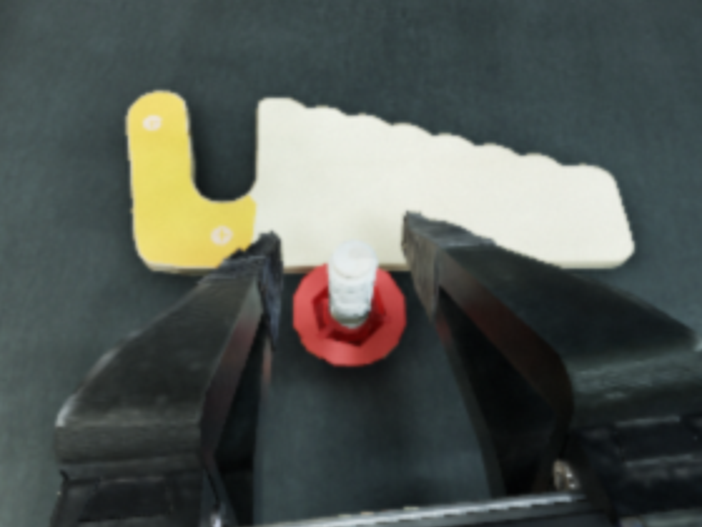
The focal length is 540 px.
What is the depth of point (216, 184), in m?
0.197
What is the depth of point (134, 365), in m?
0.083
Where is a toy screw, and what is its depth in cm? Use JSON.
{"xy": [354, 304], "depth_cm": 14.3}
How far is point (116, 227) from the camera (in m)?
0.190
